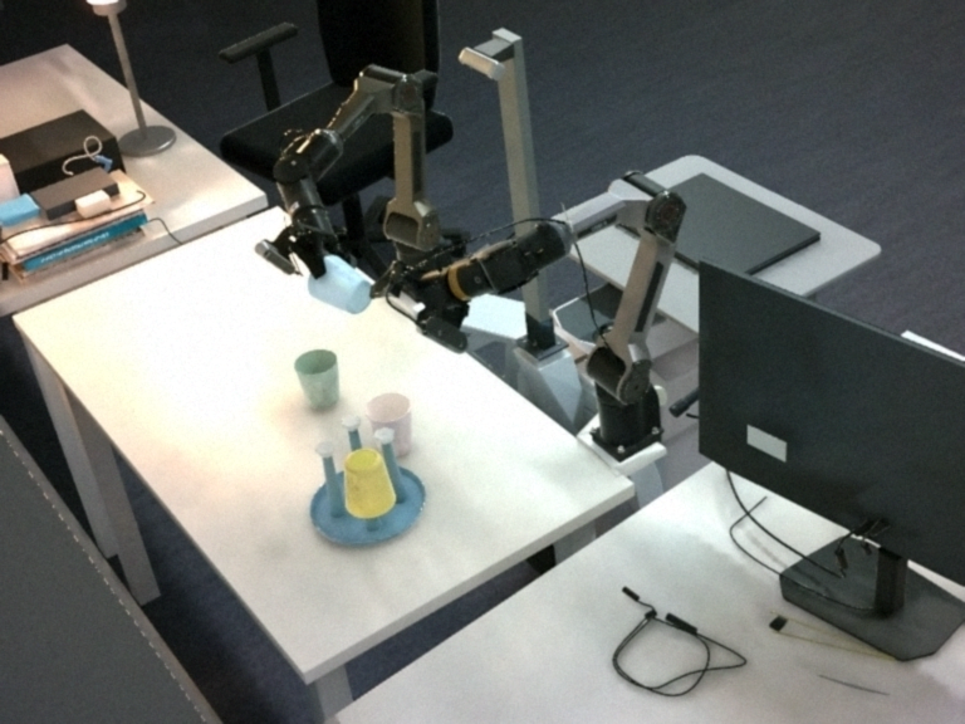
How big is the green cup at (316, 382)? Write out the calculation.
Real size ≈ 10.2 cm
Endpoints: (316, 349), (316, 408)
Size in the image = 408 − 349 = 59 px
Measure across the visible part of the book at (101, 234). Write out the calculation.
Real size ≈ 27.0 cm
Endpoints: (24, 266), (146, 217)
Size in the image = √((146 − 24)² + (266 − 217)²) = 131 px
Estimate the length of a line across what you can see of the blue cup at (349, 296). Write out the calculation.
Real size ≈ 8.3 cm
Endpoints: (323, 275), (365, 309)
Size in the image = √((365 − 323)² + (309 − 275)²) = 54 px
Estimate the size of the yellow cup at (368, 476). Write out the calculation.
Real size ≈ 10.3 cm
Endpoints: (367, 448), (371, 517)
Size in the image = √((371 − 367)² + (517 − 448)²) = 69 px
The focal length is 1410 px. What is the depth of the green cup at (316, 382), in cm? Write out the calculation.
Depth = focal length × real size ÷ size in the image = 1410 × 10.2 ÷ 59 = 243.8 cm
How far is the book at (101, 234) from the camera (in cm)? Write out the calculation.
Depth = focal length × real size ÷ size in the image = 1410 × 27.0 ÷ 131 = 290.6 cm
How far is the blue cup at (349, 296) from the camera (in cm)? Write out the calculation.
Depth = focal length × real size ÷ size in the image = 1410 × 8.3 ÷ 54 = 216.7 cm
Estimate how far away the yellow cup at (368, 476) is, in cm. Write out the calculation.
Depth = focal length × real size ÷ size in the image = 1410 × 10.3 ÷ 69 = 210.5 cm
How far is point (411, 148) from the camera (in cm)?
249.5
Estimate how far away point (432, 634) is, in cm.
300.6
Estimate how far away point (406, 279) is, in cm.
202.8
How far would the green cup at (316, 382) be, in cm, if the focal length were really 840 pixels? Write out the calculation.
Depth = focal length × real size ÷ size in the image = 840 × 10.2 ÷ 59 = 145.2 cm
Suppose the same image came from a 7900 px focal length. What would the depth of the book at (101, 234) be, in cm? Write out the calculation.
Depth = focal length × real size ÷ size in the image = 7900 × 27.0 ÷ 131 = 1628.2 cm
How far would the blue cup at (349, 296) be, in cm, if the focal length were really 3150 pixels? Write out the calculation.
Depth = focal length × real size ÷ size in the image = 3150 × 8.3 ÷ 54 = 484.2 cm
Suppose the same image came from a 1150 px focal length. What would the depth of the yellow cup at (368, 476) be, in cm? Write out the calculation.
Depth = focal length × real size ÷ size in the image = 1150 × 10.3 ÷ 69 = 171.7 cm
